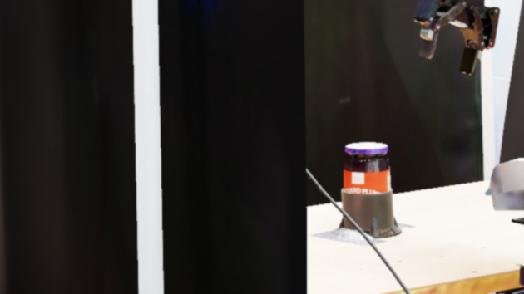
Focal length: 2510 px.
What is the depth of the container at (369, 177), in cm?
384.5
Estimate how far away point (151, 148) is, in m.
2.99
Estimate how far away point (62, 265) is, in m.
3.33
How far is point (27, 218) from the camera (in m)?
3.42
